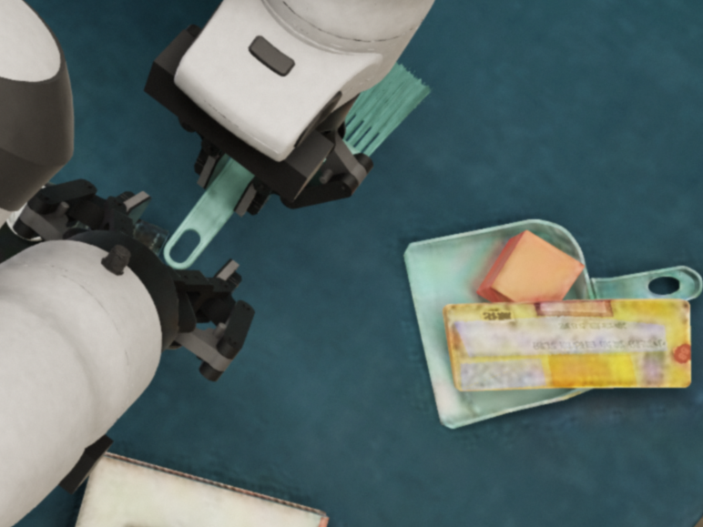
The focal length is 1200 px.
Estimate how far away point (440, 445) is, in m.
0.893
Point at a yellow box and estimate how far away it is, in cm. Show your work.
Pixel: (658, 337)
Edges: (566, 300), (567, 387)
Apparent size = √((567 - 566)² + (387 - 300)²) = 87 px
Actual size ≈ 6.2 cm
Depth = focal length · actual size / apparent size = 1200 · 6.2 / 87 = 85.5 cm
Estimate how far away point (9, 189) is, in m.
0.425
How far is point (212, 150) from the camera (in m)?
0.706
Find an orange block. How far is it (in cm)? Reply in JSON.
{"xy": [536, 281], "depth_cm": 85.3}
